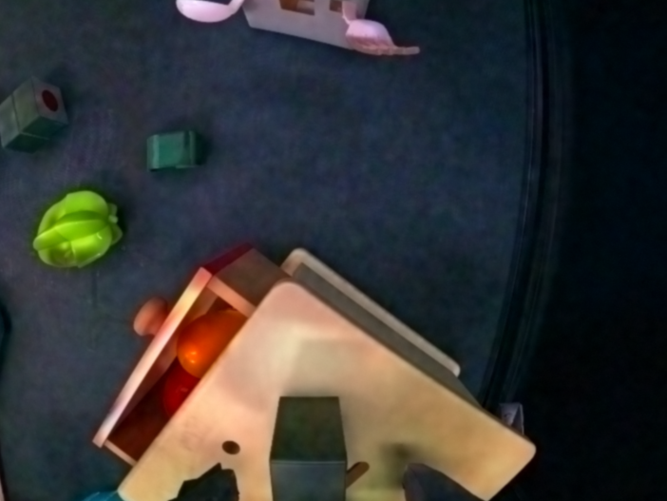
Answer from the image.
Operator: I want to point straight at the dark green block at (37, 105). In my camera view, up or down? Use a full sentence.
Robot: In the camera picture, the vertical way to aim at the dark green block at (37, 105) is up.
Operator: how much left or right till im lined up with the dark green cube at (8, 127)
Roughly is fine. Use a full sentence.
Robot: Lining my fingers up with the dark green cube at (8, 127) takes a sideways move of 9 inches left.
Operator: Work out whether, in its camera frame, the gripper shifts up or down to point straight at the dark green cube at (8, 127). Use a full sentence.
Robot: In the wrist camera image, pointing straight at the dark green cube at (8, 127) requires the gripper to move up.
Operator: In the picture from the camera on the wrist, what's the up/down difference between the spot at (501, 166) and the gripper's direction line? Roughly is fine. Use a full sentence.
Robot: Seen from the wrist camera, the spot at (501, 166) sits off the gripper axis vertically, at 5 inches up.
